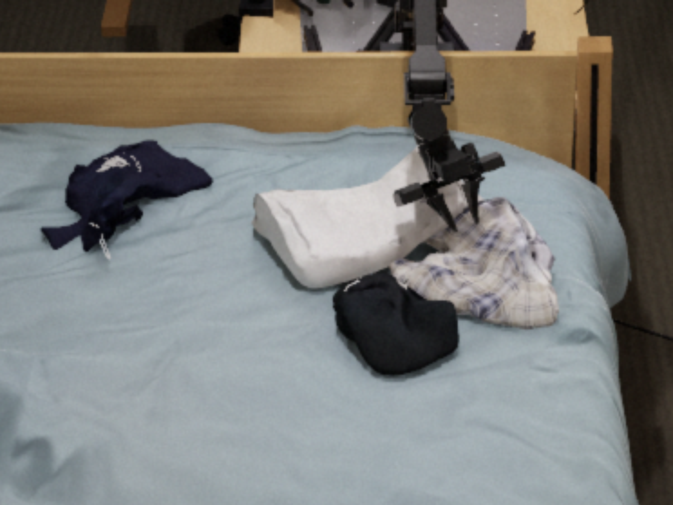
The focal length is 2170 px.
Query: Estimate the black cap's real width, not how big it looks in the image.
a) 15 cm
b) 28 cm
c) 8 cm
d) 51 cm
Result: a
